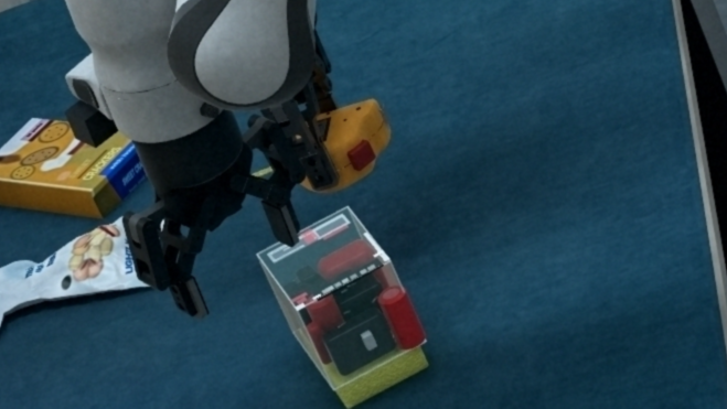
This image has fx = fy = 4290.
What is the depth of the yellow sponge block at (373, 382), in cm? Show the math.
Real span ≈ 7.2 cm
Opposite edges: (340, 400), (424, 355)
Apparent span = √((424 − 340)² + (400 − 355)²) = 95 px
Distance from the camera = focal length × real span ÷ apparent span = 4290 × 7.2 ÷ 95 = 325.1 cm
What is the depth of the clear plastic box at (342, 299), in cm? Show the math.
Real span ≈ 12.6 cm
Opposite edges: (305, 227), (378, 366)
Apparent span = √((378 − 305)² + (366 − 227)²) = 157 px
Distance from the camera = focal length × real span ÷ apparent span = 4290 × 12.6 ÷ 157 = 344.3 cm
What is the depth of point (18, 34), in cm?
393.7
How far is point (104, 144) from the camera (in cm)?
364.0
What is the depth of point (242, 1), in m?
2.879
